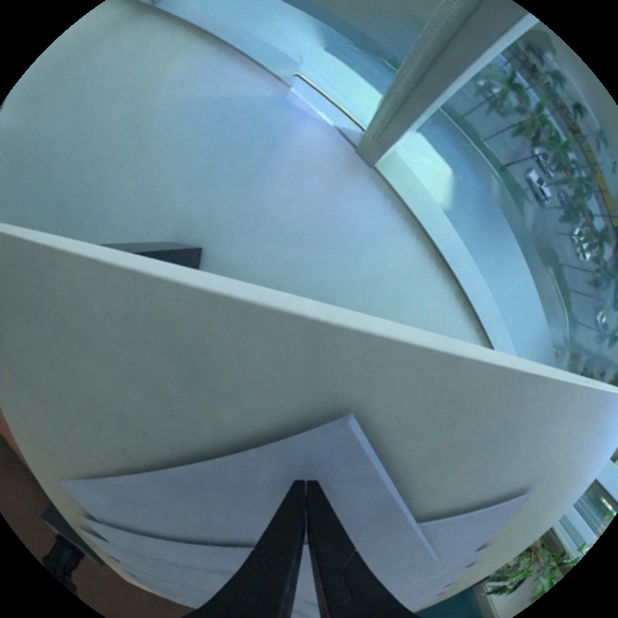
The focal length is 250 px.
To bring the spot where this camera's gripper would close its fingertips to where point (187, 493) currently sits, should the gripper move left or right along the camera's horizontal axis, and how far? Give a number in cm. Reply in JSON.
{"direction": "left", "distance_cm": 5.9}

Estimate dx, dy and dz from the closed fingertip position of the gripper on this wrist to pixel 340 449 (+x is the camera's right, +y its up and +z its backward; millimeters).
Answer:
(13, 16, -3)

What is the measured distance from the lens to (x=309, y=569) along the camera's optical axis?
0.365 feet

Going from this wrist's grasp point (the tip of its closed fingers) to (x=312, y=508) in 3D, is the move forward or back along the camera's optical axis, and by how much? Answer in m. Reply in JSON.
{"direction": "back", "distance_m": 0.017}

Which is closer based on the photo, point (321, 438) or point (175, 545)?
point (321, 438)

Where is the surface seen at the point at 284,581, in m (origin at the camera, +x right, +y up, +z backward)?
(-0.006, -0.062, -0.034)

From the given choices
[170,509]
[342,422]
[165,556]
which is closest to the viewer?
[342,422]

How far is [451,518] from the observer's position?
0.341ft

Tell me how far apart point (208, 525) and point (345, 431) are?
0.111 metres

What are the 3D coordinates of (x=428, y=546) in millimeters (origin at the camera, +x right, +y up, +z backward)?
(86, -171, -111)

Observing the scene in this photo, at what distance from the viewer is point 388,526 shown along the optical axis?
0.098m

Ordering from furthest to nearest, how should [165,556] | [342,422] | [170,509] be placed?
1. [165,556]
2. [170,509]
3. [342,422]

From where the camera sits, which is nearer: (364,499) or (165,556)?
(364,499)

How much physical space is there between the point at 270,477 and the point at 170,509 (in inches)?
3.19

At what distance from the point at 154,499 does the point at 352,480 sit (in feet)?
0.369

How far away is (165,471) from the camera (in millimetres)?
90

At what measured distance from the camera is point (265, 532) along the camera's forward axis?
5.1cm

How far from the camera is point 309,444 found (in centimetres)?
8.1

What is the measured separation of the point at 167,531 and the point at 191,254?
2.409 feet

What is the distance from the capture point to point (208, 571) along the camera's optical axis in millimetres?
121

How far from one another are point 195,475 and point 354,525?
3.30 inches

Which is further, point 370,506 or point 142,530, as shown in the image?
point 142,530

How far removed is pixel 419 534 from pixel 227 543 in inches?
4.77

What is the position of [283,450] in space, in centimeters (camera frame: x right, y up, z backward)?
(-0.9, -5.1, -8.2)

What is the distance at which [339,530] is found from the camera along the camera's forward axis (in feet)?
0.169

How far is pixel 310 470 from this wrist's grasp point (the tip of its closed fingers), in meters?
0.008

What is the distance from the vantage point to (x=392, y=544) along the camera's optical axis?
106 mm
